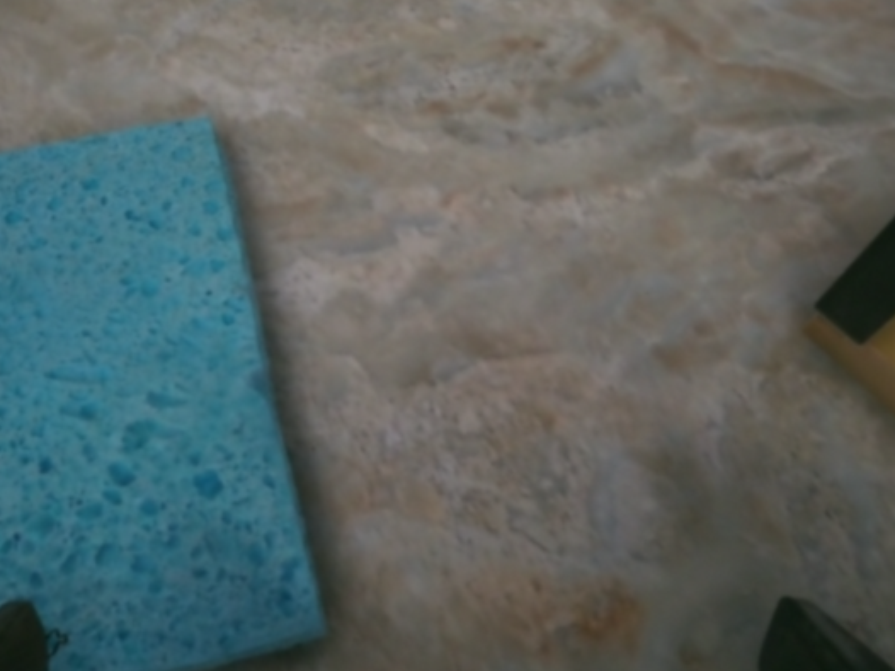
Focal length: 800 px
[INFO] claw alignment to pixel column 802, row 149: Right by 105 mm / up by 19 mm
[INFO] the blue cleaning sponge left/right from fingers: Left by 53 mm
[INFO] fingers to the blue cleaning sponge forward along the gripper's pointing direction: 60 mm
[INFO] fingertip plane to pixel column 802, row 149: 130 mm
